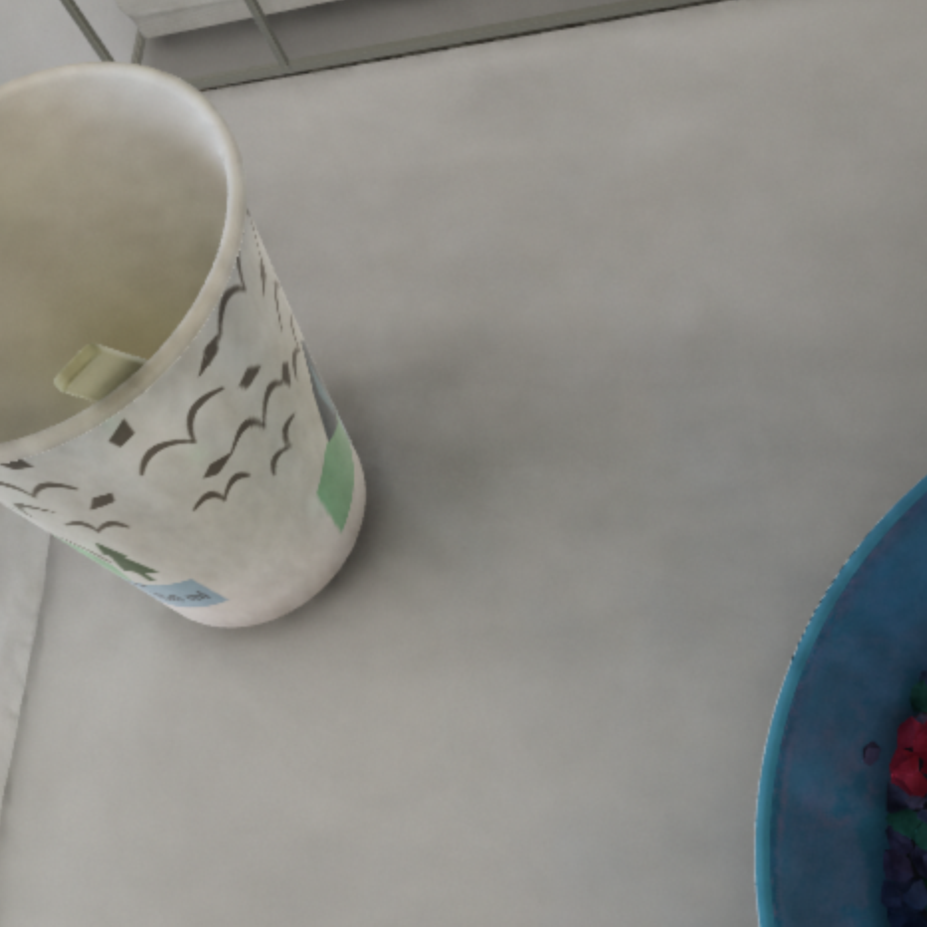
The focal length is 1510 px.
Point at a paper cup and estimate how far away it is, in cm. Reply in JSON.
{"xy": [108, 205], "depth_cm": 32.8}
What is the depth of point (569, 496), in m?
0.35
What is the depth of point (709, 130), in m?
0.38
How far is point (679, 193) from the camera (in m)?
0.37
